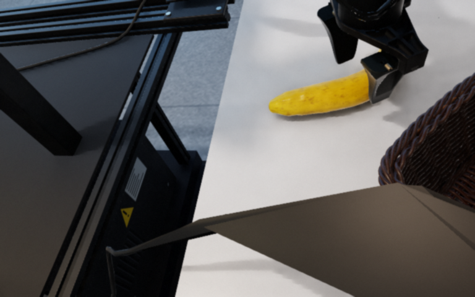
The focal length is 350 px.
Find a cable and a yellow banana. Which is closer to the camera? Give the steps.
Cable: at (98, 46), depth ≈ 66.6 cm
Yellow banana: at (317, 96), depth ≈ 41.0 cm
Depths: 41.0 < 66.6
Closer to the camera: yellow banana
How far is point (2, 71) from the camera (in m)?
0.414
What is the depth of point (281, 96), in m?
0.427
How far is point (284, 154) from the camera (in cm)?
41.2
